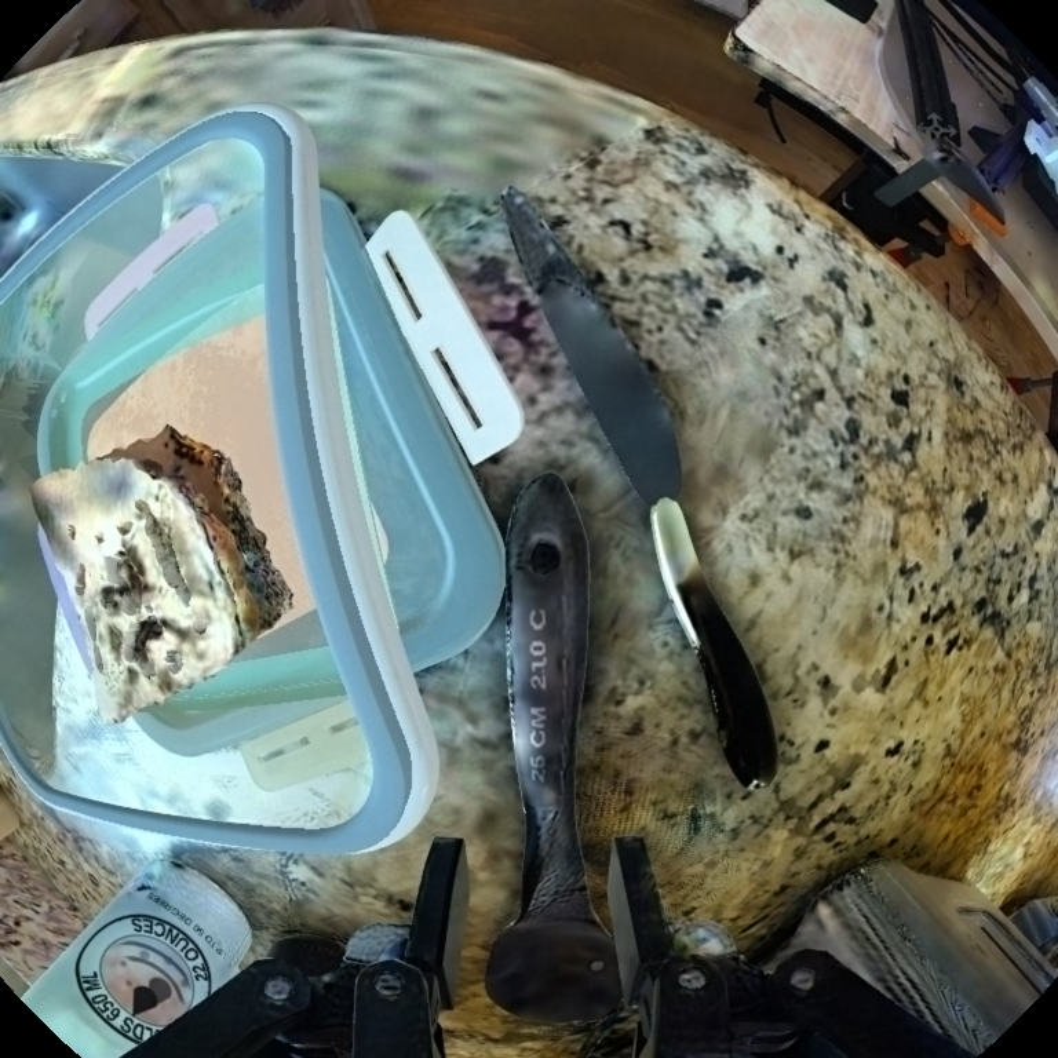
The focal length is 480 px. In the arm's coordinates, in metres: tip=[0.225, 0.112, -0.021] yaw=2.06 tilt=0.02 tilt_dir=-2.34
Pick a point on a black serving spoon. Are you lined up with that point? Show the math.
Black serving spoon: pixel (542, 948)
Spot straight below the gripper: (536, 784)
Error right in the image ≈ 0.004 m
Error up in the image ≈ -0.114 m
Image right, in the arm's axes = (cos(yaw), sin(yaw)) = (cos(2.06), sin(2.06)) = (-0.470, 0.883)
Image up, in the arm's axes = (-sin(yaw), cos(yaw)) = (-0.883, -0.470)
Move = error right * image right + error up * image up = 0.004 * (-0.470, 0.883) + (-0.114) * (-0.883, -0.470) = (0.099, 0.057) m
Target = tip + move = (0.225, 0.112) + (0.099, 0.057) = (0.324, 0.169) m
Distance to move = sqrt(0.099^2 + 0.057^2) = 0.114 m
Lined up (within 0.02 m)? 0.114 >= 0.02, so no
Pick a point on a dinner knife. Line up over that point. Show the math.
Dinner knife: pixel (598, 335)
Spot straight below the gripper: (536, 784)
Error right in the image ≈ 0.018 m
Error up in the image ≈ 0.133 m
Image right, in the arm's axes = (cos(yaw), sin(yaw)) = (cos(2.06), sin(2.06)) = (-0.470, 0.883)
Image up, in the arm's axes = (-sin(yaw), cos(yaw)) = (-0.883, -0.470)
Move = error right * image right + error up * image up = 0.018 * (-0.470, 0.883) + 0.133 * (-0.883, -0.470) = (-0.126, -0.047) m
Target = tip + move = (0.225, 0.112) + (-0.126, -0.047) = (0.099, 0.065) m
Distance to move = sqrt((-0.126)^2 + (-0.047)^2) = 0.134 m
Lined up before moving (within 0.02 m)? 0.134 >= 0.02, so no
